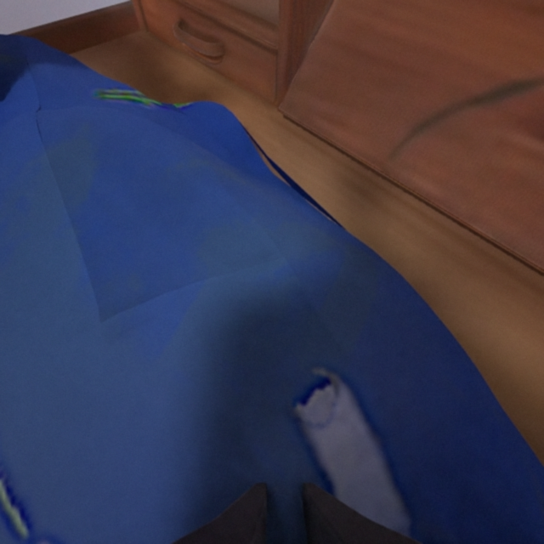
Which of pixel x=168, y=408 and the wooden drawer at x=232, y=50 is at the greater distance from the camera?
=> The farther one is the wooden drawer at x=232, y=50.
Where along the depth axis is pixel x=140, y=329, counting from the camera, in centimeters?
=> Its depth is about 10.8 centimeters.
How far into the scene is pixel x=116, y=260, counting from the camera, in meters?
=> I'd estimate 0.122 meters.
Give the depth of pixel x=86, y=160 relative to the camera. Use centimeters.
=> The camera is 13.9 centimeters from pixel x=86, y=160.
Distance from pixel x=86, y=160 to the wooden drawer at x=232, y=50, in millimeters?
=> Close to 280 millimeters.
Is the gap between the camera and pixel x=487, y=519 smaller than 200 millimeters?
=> yes
